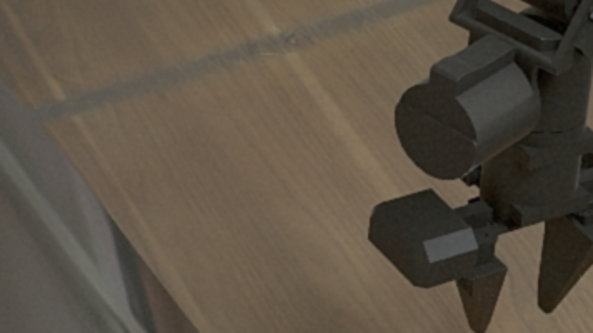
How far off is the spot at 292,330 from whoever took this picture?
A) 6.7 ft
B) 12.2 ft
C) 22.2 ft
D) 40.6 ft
A
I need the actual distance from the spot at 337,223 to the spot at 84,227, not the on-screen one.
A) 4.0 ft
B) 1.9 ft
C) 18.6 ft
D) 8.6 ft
A
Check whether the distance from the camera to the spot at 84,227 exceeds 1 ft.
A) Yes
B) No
A
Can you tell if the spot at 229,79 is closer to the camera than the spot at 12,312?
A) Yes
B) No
B
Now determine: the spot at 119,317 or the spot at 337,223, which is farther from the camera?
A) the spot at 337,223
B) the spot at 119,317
A
